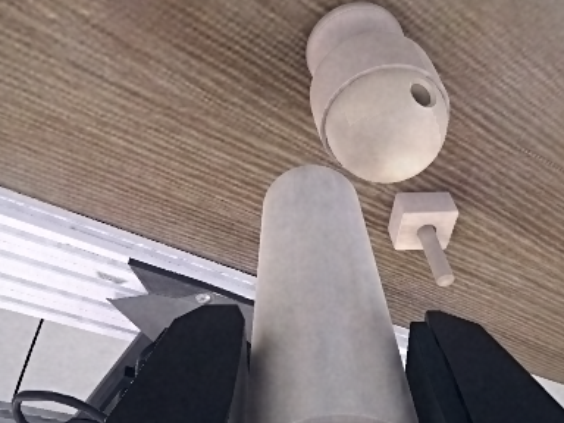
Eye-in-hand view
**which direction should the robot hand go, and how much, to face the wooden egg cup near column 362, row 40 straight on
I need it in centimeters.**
1.7 centimeters right, 4.0 centimeters up.

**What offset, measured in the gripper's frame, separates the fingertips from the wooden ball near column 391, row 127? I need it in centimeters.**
2.4 centimeters right, 1.8 centimeters up, 8.1 centimeters forward.

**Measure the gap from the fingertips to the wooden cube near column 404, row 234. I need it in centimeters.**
Approximately 19.1 centimeters.

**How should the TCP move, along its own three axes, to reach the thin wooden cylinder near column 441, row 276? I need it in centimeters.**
6.4 centimeters right, 7.7 centimeters down, 13.7 centimeters forward.

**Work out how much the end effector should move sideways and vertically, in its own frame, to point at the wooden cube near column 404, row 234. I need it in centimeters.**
5.2 centimeters right, 7.1 centimeters down.

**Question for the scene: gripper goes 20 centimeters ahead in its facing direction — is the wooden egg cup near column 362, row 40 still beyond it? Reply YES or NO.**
NO.

